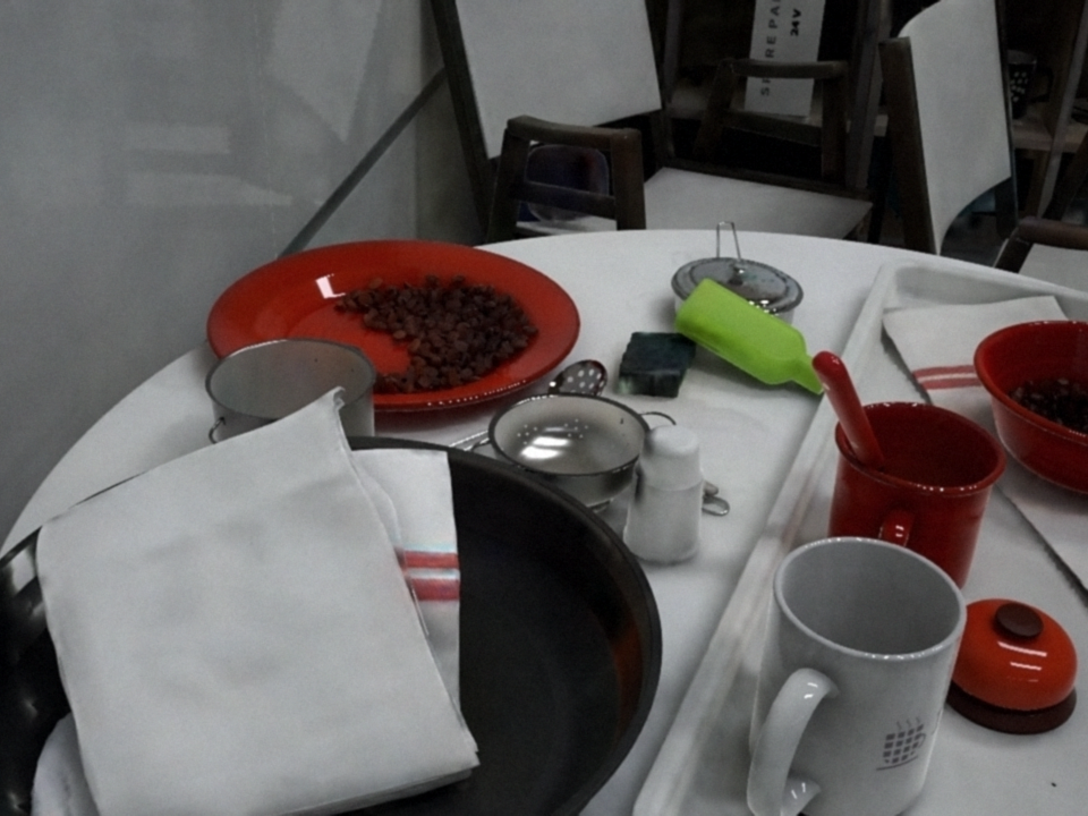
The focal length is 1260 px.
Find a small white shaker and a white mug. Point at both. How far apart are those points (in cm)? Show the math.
Small white shaker: at (676, 461), depth: about 67.7 cm
White mug: at (881, 628), depth: about 58.2 cm
Offset across the image: about 11.6 cm
Depth offset = 67.7 - 58.2 = 9.5 cm
Distance = sqrt(offset across the image^2 + depth offset^2) = sqrt(11.6^2 + 9.5^2) = 15.0 cm
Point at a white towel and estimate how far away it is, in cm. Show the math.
Pixel: (184, 637)
Edge pixels: (48, 630), (458, 588)
Span in the image = sqrt((458 - 48)^2 + (630 - 588)^2) = 412 px
Physical span: about 17.0 cm
Depth = focal length * physical span / span in the image = 1260 * 17.0 / 412 = 52.0 cm
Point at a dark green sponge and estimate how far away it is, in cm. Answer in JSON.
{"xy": [662, 376], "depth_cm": 85.4}
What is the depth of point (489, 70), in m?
1.931
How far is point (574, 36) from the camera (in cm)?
205.9
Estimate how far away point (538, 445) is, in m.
0.777
